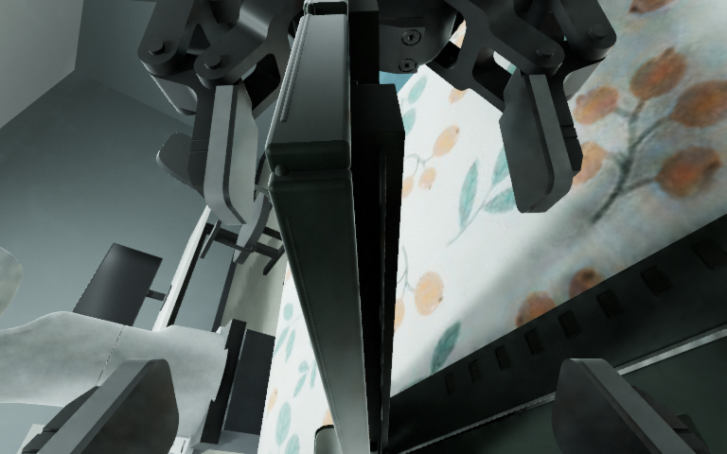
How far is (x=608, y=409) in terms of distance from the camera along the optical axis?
0.065 meters

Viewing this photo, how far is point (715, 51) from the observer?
143mm

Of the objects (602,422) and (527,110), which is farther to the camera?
(527,110)

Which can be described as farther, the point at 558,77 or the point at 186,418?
the point at 186,418

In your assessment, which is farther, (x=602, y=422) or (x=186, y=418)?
(x=186, y=418)

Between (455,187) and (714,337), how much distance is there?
0.158 m

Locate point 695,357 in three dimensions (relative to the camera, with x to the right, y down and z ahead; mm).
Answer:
(98, 39, 109)

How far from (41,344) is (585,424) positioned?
56.3 centimetres

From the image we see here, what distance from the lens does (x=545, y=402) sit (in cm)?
14.6

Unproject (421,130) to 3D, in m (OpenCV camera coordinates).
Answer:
(0.052, -0.086, 0.327)

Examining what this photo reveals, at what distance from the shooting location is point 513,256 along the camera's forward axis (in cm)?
18.7

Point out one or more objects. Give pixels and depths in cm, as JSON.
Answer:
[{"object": "black folding stand", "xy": [337, 176], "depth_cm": 2.4}]

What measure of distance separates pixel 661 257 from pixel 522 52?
0.085 meters

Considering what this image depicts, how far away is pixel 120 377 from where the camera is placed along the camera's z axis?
0.070m

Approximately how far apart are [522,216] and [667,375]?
9.5cm

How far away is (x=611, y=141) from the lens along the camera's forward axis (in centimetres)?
16.6

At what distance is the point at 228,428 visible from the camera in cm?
48.1

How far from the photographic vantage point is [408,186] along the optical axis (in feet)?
1.009
